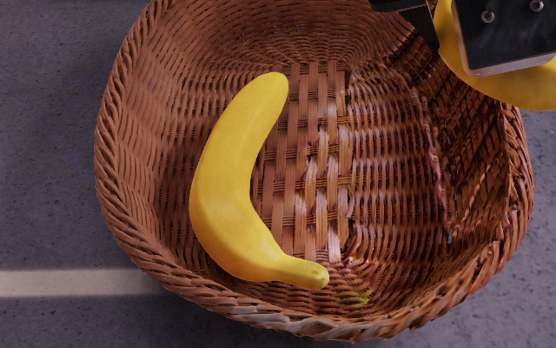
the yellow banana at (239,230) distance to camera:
0.407 m
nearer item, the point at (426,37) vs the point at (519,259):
The point at (426,37)
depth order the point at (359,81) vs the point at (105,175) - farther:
The point at (359,81)
